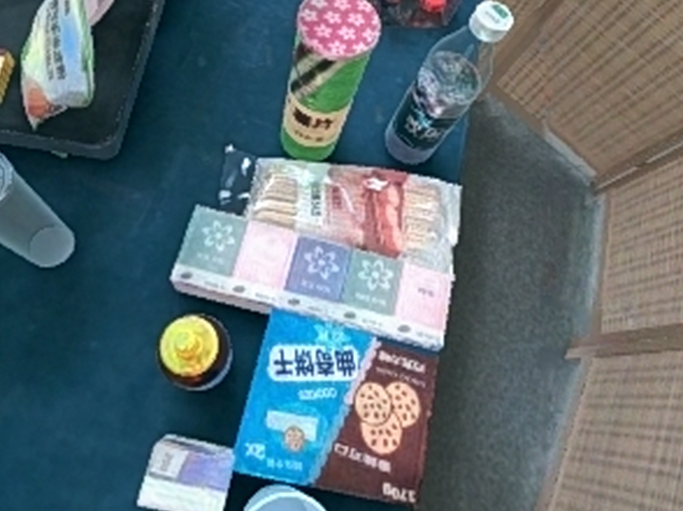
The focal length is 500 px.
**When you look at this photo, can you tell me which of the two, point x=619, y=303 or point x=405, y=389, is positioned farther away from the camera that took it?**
Of the pair point x=619, y=303 and point x=405, y=389, the one farther out is point x=619, y=303.

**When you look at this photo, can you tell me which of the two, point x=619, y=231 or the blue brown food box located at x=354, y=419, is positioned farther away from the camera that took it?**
Of the pair point x=619, y=231 and the blue brown food box located at x=354, y=419, the one farther out is point x=619, y=231.

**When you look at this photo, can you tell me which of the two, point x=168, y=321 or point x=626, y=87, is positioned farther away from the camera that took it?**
Of the pair point x=168, y=321 and point x=626, y=87, the one farther out is point x=626, y=87.

